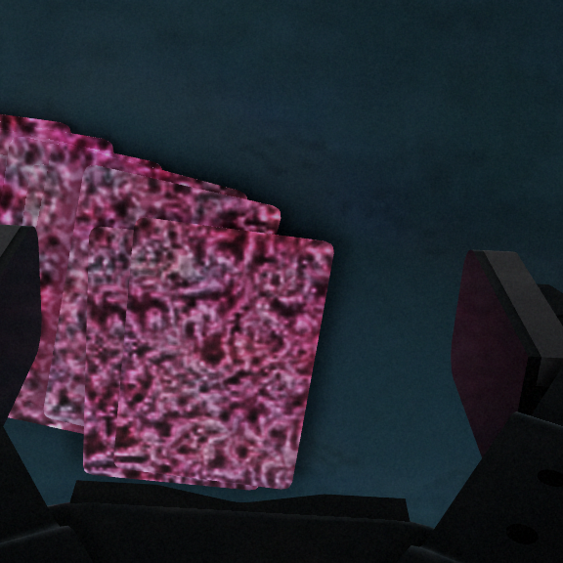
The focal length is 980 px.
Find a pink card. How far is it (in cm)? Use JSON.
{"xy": [205, 413], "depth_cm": 30.0}
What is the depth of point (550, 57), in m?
0.261
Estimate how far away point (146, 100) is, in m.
0.270
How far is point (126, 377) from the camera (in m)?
0.296
